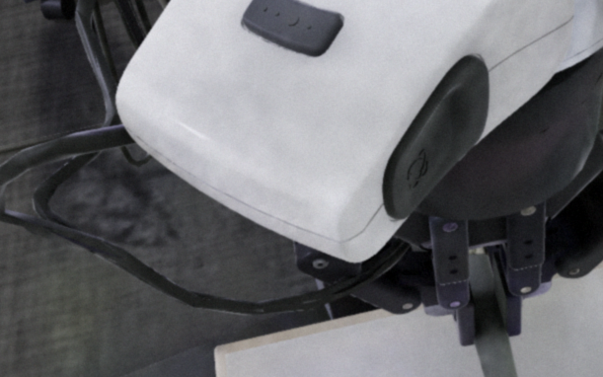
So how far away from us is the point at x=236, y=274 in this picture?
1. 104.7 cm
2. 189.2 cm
1
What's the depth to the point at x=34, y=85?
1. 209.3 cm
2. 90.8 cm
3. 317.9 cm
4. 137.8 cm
4
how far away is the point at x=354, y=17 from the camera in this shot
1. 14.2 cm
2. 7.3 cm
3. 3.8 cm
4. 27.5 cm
1
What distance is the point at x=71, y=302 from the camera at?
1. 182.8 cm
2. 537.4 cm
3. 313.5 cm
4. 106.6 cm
4
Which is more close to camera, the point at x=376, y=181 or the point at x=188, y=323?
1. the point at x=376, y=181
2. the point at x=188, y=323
1
